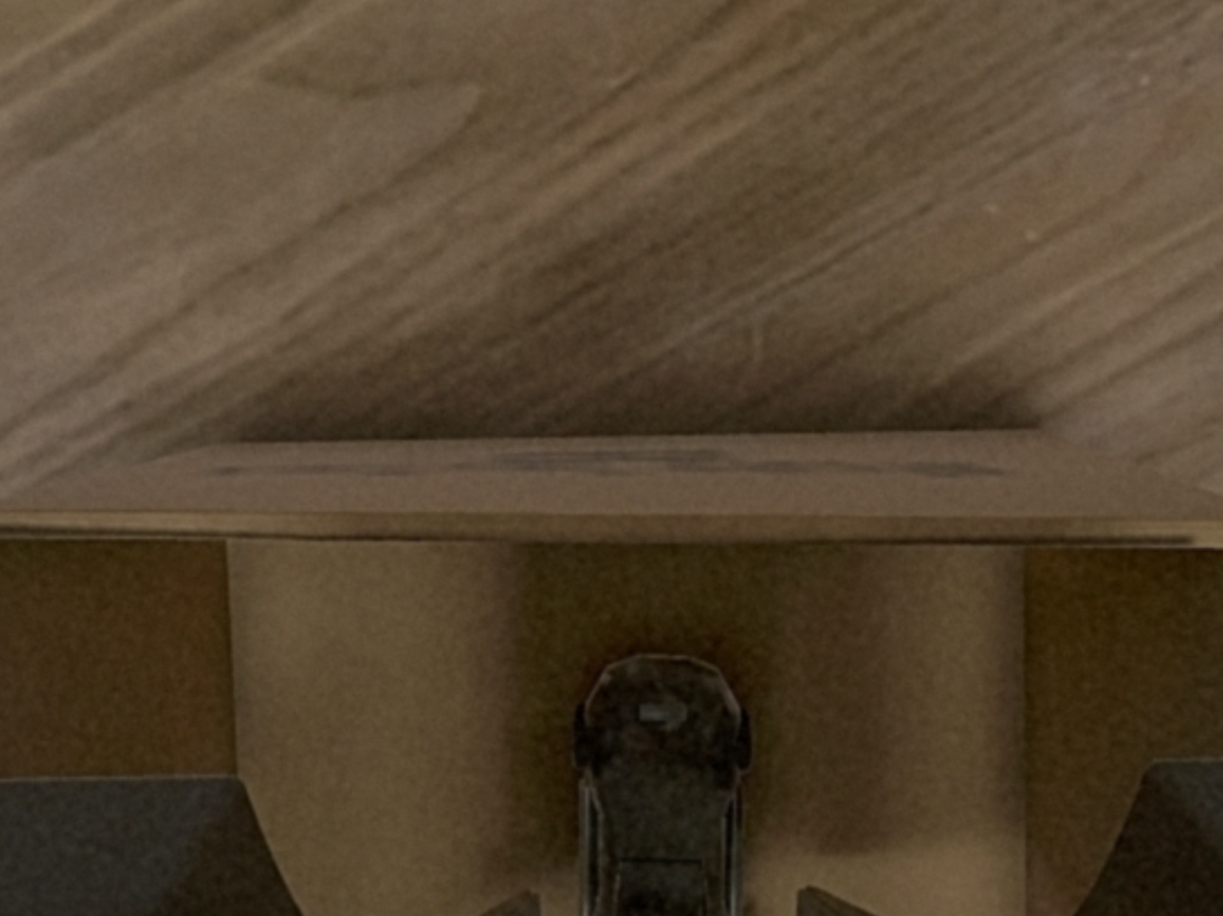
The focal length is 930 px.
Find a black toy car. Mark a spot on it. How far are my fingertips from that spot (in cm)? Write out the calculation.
Where the fingertips would meet: pixel (668, 911), depth ≈ 14.7 cm
Black toy car: pixel (687, 755), depth ≈ 15.1 cm
Ahead = object depth − fingertip depth = 15.1 − 14.7 = 0.4 cm
Right of the fingertips ≈ 0.3 cm
Down from the fingertips ≈ -2.3 cm
Distance = √(ahead² + right² + down²) = √(0.4² + 0.3² + (-2.3)²) = 2.4 cm
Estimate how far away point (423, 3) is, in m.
0.161
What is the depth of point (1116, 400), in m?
0.162
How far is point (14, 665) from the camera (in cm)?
11.0
